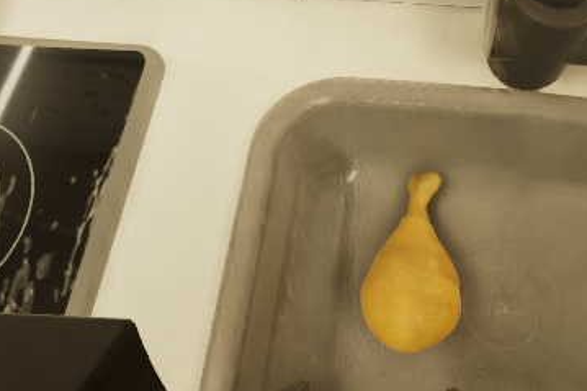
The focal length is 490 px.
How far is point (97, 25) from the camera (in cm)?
25.2
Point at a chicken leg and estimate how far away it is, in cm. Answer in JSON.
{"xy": [407, 319], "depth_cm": 21.6}
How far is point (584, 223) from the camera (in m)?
0.268
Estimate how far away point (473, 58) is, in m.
0.235
